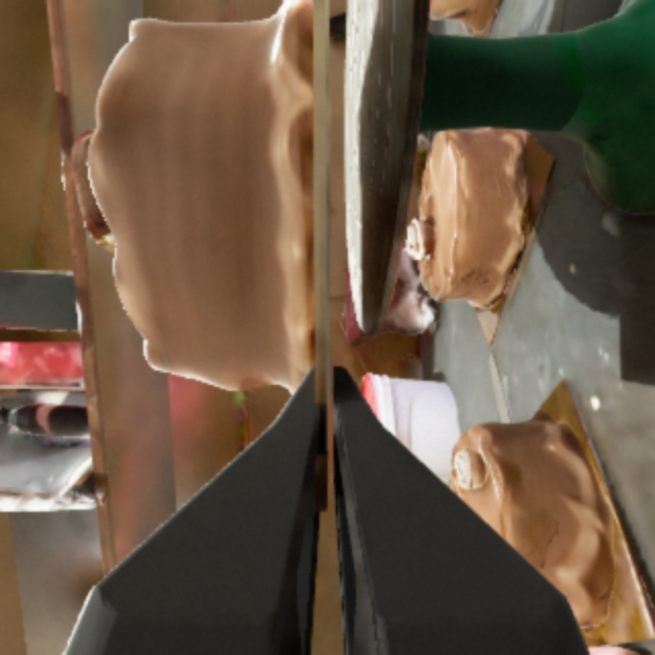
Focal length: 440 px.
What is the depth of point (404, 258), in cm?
74.1
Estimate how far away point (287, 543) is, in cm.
5.0
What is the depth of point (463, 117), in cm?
23.5
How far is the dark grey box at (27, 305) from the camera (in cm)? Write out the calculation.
Actual size ≈ 8.3 cm
Edge pixels: (27, 270), (27, 329)
Size in pixels = 329 - 270 = 59 px
Distance from the camera = focal length · actual size / size in pixels = 440 · 8.3 / 59 = 61.9 cm
